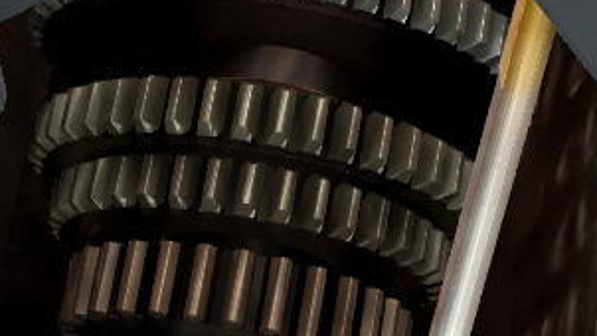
Checking: how far is the point at (356,244) from my camera right now? Answer in a sentence.
Answer:
Along the camera's viewing axis, the point at (356,244) is 0.635 m out.
The point at (119,50) — depth? Answer in a sentence.
Answer:
The distance from the camera to the point at (119,50) comes out to 0.712 m.
Are the camera and the point at (80,6) less than 1 m apart? Answer yes or no.
Answer:
yes
Guess how far the point at (70,52) is from the lens. Answer in a sentence.
Answer:
The range from the camera to the point at (70,52) is 0.715 m.
The point at (70,52) to the point at (10,293), how far? Answer in a sentence.
Answer:
The distance separating the point at (70,52) and the point at (10,293) is roughly 0.261 m.
In the actual world, the point at (356,244) is how far from the point at (80,6)? Answer in a sentence.
Answer:
The segment joining the point at (356,244) and the point at (80,6) has a length of 0.135 m.
Give the depth of the point at (556,289) relative to the camera. Answer in a sentence.
Answer:
The photo places the point at (556,289) at a depth of 0.705 m.
